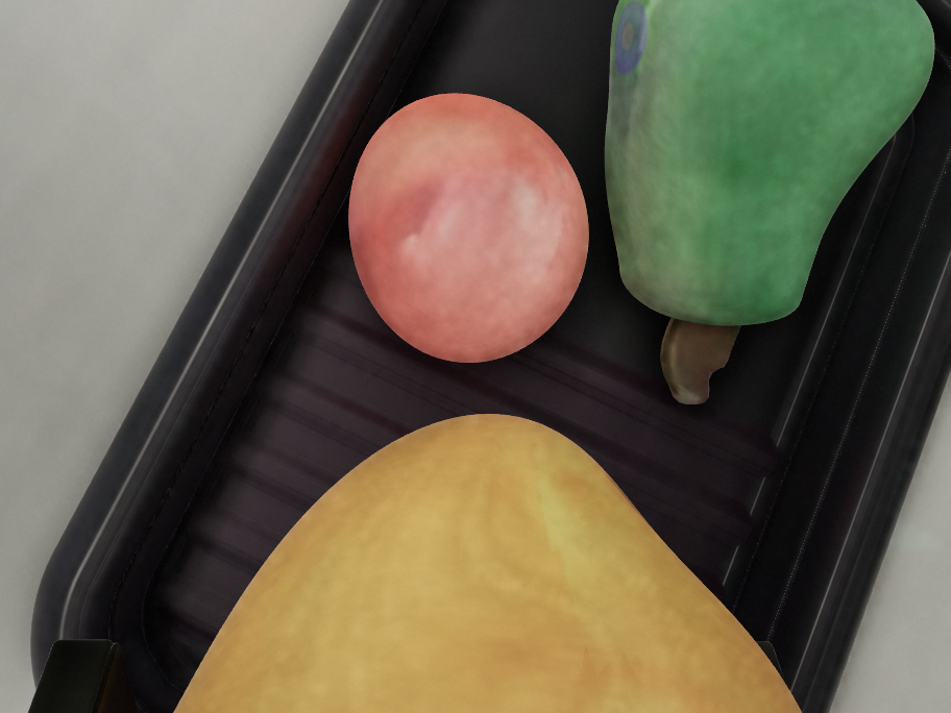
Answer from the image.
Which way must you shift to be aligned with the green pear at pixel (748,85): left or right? right
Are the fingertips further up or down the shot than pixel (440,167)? down
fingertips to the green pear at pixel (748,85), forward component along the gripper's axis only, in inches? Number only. 4.1
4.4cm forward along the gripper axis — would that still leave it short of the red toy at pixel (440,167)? yes
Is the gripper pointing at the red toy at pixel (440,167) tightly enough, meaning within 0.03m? yes
